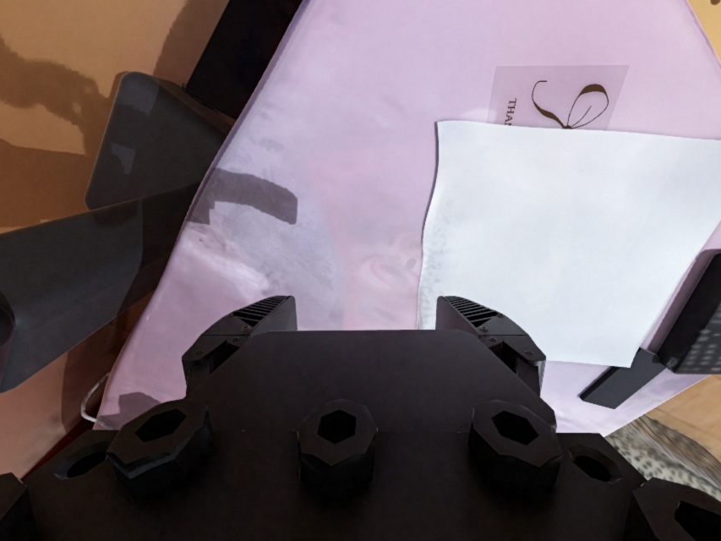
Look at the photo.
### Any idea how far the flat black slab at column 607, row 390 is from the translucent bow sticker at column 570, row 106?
18.4 inches

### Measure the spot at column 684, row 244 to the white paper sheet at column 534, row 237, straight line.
7.6 inches

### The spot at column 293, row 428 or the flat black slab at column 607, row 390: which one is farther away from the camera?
The flat black slab at column 607, row 390

